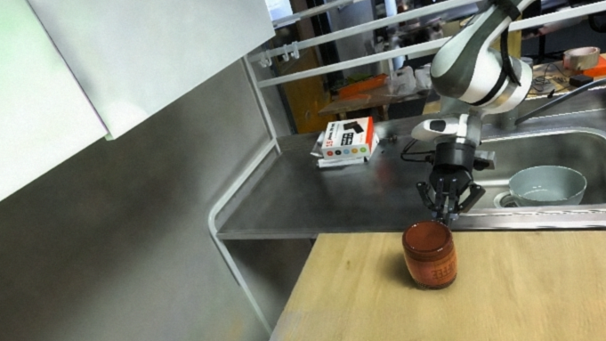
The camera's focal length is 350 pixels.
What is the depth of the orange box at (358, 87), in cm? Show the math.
Actual size ≈ 33.5 cm
Endpoints: (332, 95), (389, 78)
Size in the image = √((389 - 332)² + (95 - 78)²) = 59 px
Distance from the camera = focal length · actual size / size in the image = 350 · 33.5 / 59 = 198.7 cm
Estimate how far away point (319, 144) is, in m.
1.31
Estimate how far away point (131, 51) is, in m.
0.51
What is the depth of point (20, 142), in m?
0.37
